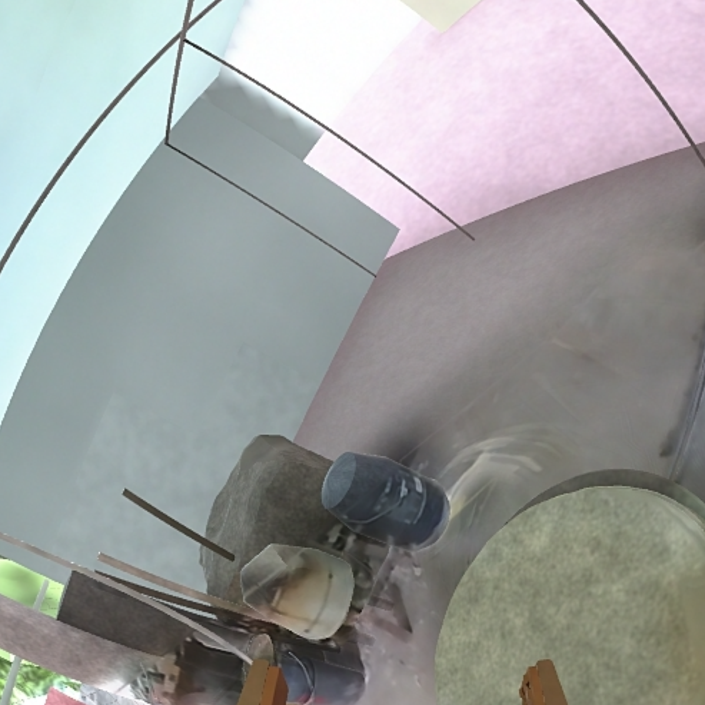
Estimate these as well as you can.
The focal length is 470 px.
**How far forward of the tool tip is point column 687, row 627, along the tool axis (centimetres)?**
Approximately 16.6 cm

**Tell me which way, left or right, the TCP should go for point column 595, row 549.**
Right

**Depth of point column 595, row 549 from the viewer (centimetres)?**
Approximately 48.2 cm

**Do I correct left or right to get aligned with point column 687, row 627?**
Right

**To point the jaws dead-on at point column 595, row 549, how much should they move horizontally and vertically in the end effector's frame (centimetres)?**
21.2 cm right and 24.5 cm down

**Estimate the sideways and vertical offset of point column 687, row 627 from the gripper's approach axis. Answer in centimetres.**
26.3 cm right and 23.2 cm down

